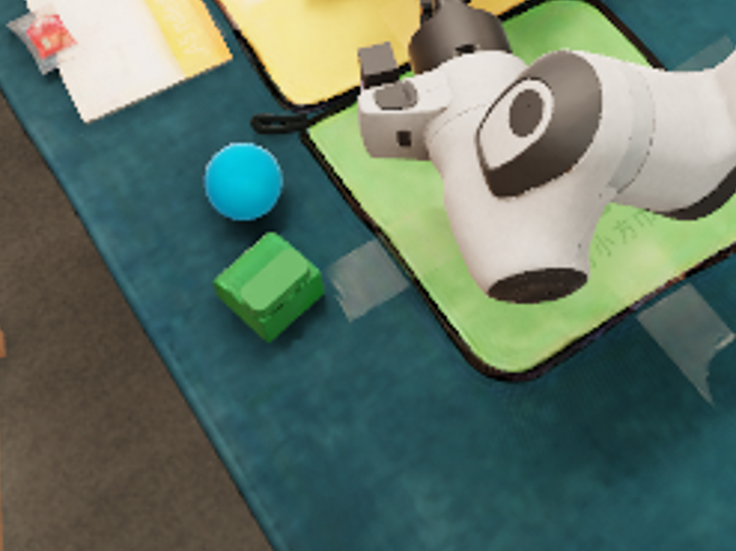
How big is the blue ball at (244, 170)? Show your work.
Physical size ≈ 6.2 cm
Edges: (244, 142), (244, 219)
Apparent size = 219 − 142 = 77 px
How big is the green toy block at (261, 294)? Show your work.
Physical size ≈ 6.6 cm
Edges: (241, 315), (300, 256)
Apparent size = √((300 − 241)² + (315 − 256)²) = 83 px
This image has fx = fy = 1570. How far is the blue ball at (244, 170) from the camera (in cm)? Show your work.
Depth = focal length × physical size ÷ apparent size = 1570 × 6.2 ÷ 77 = 126.4 cm
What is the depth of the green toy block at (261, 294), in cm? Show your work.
Depth = focal length × physical size ÷ apparent size = 1570 × 6.6 ÷ 83 = 124.8 cm
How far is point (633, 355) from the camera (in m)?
1.209
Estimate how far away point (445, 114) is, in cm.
111.1
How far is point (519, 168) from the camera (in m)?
1.022
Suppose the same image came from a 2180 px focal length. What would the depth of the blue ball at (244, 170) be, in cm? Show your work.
Depth = focal length × physical size ÷ apparent size = 2180 × 6.2 ÷ 77 = 175.5 cm
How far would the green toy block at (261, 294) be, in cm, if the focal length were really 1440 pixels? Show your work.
Depth = focal length × physical size ÷ apparent size = 1440 × 6.6 ÷ 83 = 114.5 cm
